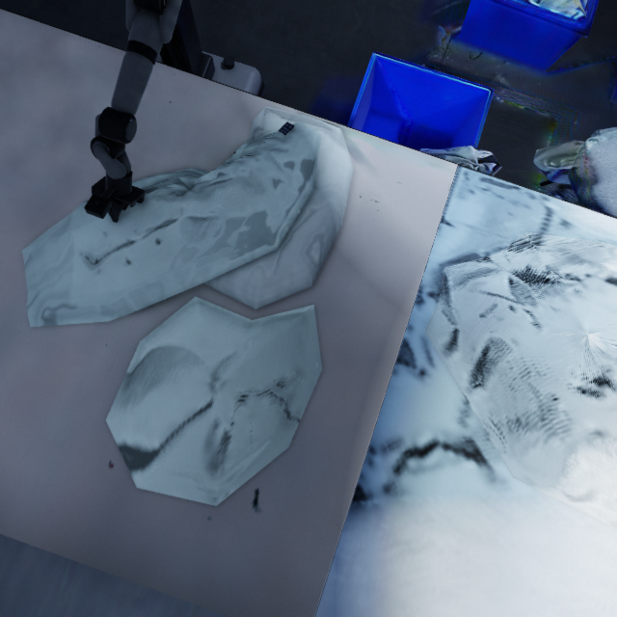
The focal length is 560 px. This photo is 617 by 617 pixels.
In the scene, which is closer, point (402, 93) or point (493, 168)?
point (493, 168)

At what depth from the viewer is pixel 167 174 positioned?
4.563 ft

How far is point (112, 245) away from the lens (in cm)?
131.7

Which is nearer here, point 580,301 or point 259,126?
point 580,301

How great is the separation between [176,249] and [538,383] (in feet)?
2.976

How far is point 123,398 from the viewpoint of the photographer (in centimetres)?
131.1

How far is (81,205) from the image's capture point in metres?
1.385

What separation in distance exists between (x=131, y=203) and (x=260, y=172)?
301 mm

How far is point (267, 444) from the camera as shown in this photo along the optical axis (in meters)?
1.302

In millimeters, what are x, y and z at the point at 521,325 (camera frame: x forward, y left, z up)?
(1337, -508, -40)

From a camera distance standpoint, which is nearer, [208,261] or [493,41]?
[208,261]

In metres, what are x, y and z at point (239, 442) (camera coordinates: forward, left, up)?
(1.285, 0.158, -0.309)

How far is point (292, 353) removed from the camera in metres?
1.336

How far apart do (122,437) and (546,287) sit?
1.069 metres

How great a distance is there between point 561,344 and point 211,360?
82.8 centimetres

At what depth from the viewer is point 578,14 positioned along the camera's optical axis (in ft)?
6.664

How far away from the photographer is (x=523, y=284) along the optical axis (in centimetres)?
136.6

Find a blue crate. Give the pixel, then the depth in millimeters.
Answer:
[509,43], 2202 millimeters
